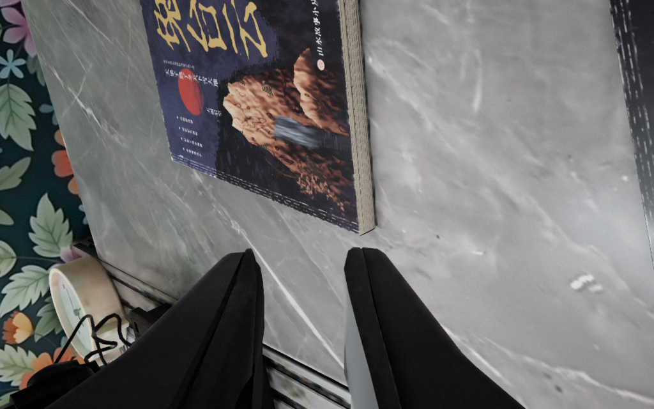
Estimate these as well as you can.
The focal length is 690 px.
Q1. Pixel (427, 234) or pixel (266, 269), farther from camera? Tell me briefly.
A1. Probably pixel (266, 269).

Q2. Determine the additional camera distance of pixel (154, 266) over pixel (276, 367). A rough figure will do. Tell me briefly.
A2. Just about 5 inches.

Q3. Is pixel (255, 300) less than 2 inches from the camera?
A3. no

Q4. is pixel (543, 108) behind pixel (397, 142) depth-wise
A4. no

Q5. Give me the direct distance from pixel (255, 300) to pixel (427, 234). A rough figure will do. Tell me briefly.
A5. Best guess: 11 inches.

